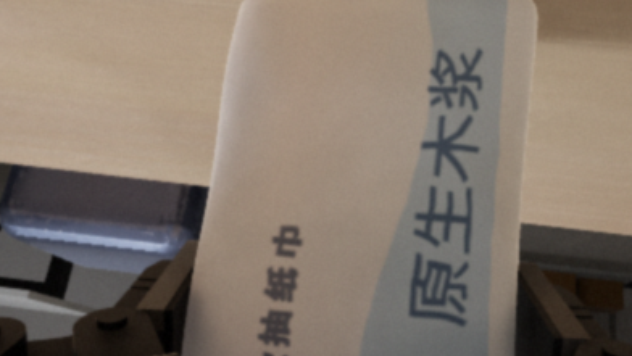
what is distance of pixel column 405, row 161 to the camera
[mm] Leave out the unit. 128
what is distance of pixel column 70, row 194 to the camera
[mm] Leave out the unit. 657
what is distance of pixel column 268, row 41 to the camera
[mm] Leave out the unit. 134
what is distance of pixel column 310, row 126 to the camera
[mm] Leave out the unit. 130
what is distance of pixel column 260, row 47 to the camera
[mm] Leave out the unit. 134
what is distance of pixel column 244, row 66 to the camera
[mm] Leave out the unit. 134
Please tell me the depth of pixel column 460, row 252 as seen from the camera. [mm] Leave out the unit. 125
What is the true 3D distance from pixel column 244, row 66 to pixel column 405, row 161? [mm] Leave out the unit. 39
